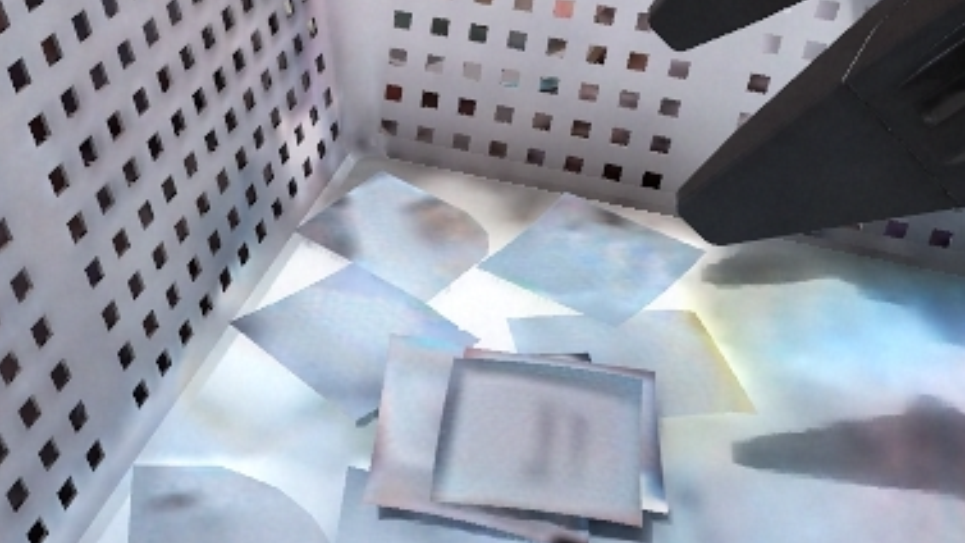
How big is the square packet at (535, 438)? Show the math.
Physical size ≈ 4.6 cm
Opposite edges: (440, 427), (639, 451)
Size in the image = √((639 − 440)² + (451 − 427)²) = 200 px
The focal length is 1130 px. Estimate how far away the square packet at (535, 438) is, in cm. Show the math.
Depth = focal length × physical size ÷ size in the image = 1130 × 4.6 ÷ 200 = 26.0 cm
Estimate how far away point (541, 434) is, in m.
0.26
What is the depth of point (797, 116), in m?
0.16
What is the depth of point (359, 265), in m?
0.33
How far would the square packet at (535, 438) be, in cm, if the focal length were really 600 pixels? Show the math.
Depth = focal length × physical size ÷ size in the image = 600 × 4.6 ÷ 200 = 13.8 cm
